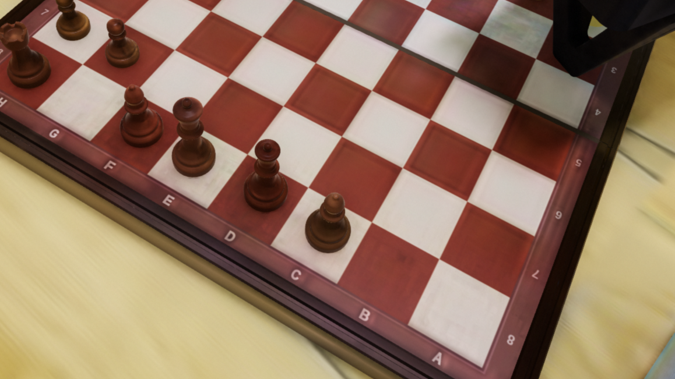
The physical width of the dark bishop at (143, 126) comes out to 13 millimeters.
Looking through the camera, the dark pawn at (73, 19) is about 260 millimeters away.
